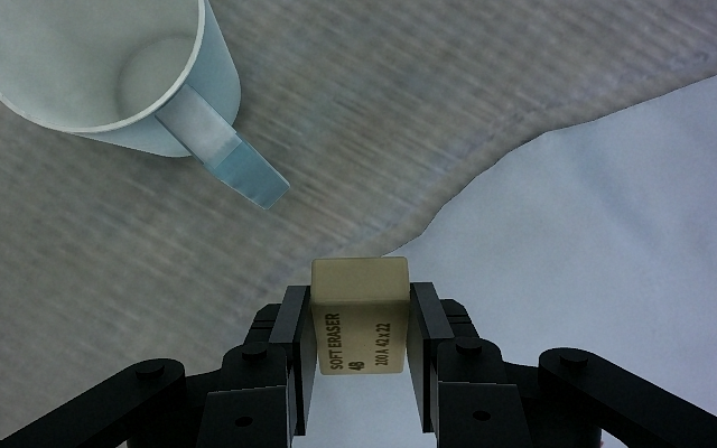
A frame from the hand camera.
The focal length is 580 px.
Query: How far does the spot at (410, 160) lie from the point of view of this shot in millimeters?
Result: 295
Query: By how much does the camera's distance to the spot at (573, 279) exceed its distance to the spot at (467, 429) in millimeters?
Result: 213
Query: Depth estimate for the small beige block located at (350, 305), please. Answer in millimeters.
Result: 143
